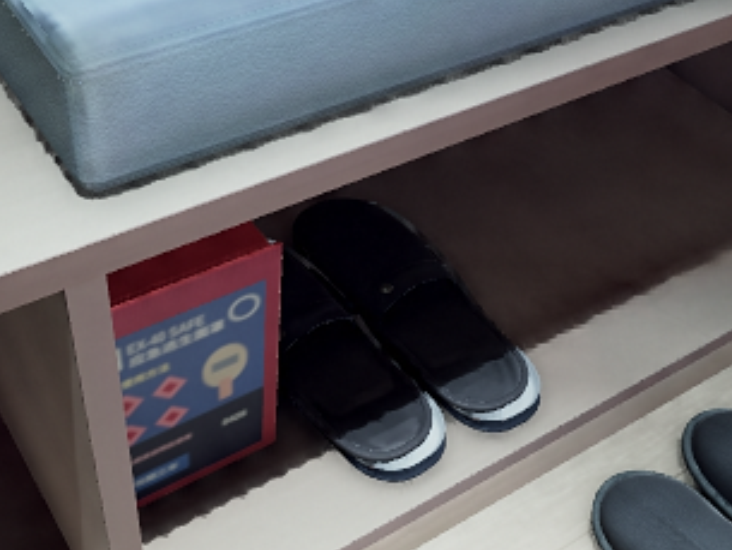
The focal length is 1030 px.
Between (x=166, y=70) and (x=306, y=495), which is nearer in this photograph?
(x=166, y=70)

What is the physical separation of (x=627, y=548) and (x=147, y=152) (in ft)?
1.713

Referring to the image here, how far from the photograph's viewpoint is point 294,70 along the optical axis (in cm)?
41.9

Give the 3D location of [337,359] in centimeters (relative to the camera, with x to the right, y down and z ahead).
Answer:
(-2.2, 6.5, 79.6)

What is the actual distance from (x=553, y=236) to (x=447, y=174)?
122mm

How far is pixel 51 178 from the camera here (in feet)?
1.352

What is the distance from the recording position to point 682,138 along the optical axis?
3.493 ft

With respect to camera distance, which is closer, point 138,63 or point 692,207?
point 138,63

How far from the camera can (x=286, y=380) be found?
2.551 feet

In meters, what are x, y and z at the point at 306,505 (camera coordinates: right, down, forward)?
(-0.042, 0.161, 0.721)

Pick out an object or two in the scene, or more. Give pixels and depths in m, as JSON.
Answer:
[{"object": "black sandal", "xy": [322, 387], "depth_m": 0.774}]

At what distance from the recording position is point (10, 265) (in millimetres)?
377

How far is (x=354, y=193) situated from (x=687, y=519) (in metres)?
0.409

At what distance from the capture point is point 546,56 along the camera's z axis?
1.660ft

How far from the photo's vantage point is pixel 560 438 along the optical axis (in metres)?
0.814

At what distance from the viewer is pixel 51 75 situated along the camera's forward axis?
375 millimetres

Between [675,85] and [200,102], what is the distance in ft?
2.785

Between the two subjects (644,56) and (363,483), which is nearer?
(644,56)
